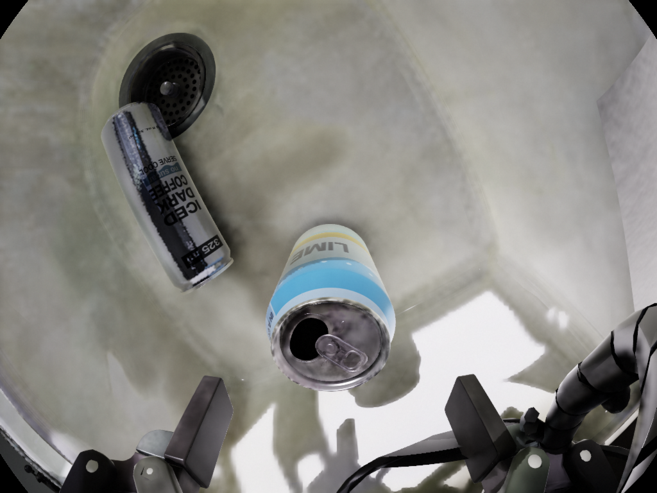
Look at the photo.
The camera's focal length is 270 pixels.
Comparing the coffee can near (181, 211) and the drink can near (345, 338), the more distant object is the coffee can.
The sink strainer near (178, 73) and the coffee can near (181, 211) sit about 15.4cm from each other.
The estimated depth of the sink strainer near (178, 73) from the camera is 19.6cm.
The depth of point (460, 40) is 10.5cm.
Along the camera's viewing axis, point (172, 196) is 16.6cm out.
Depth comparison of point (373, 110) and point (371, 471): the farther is point (373, 110).
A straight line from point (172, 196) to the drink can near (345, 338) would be 15.0cm long.
